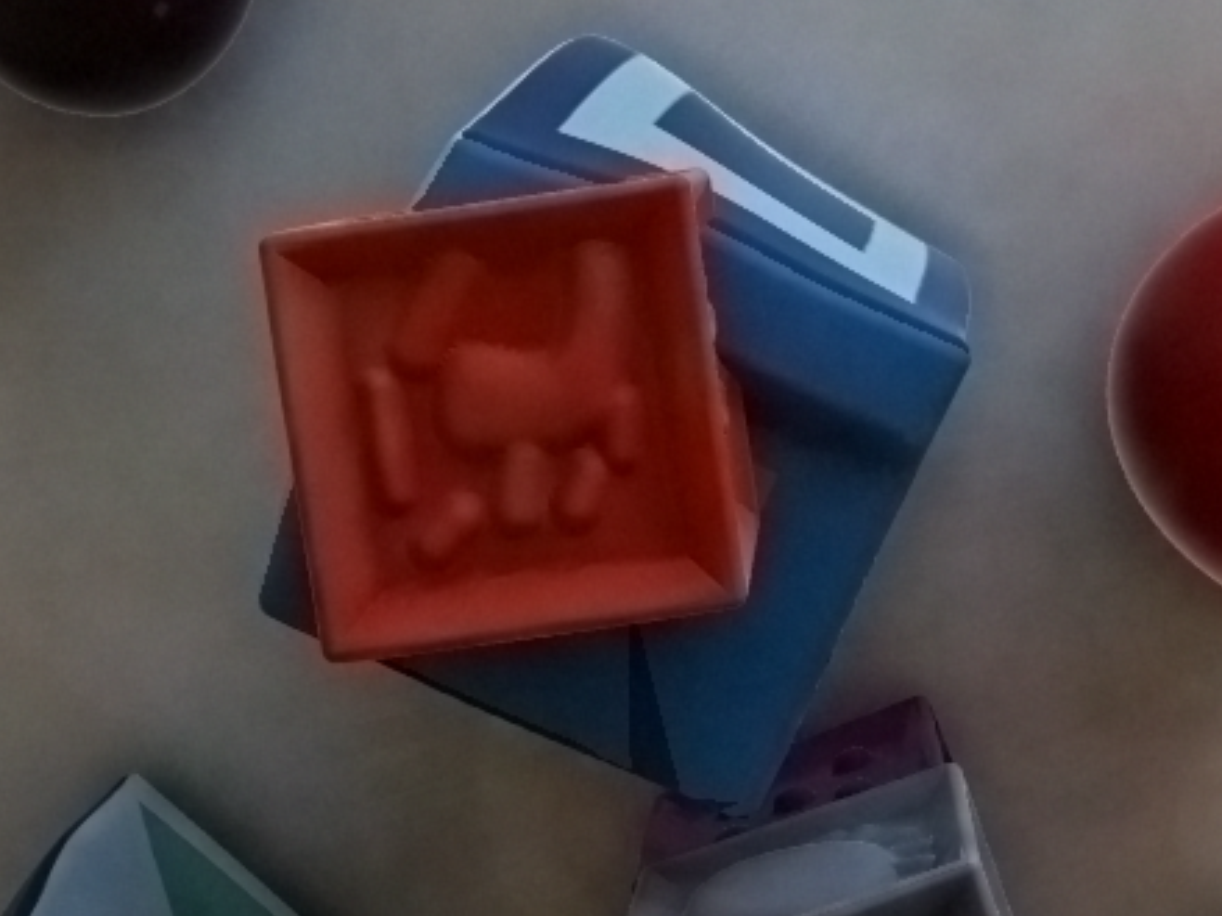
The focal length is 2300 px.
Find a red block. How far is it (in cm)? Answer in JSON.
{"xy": [452, 485], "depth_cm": 28.8}
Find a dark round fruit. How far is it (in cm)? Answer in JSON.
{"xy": [98, 15], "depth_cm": 37.1}
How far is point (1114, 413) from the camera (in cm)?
37.5
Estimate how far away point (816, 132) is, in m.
0.420
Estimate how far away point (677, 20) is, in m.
0.420
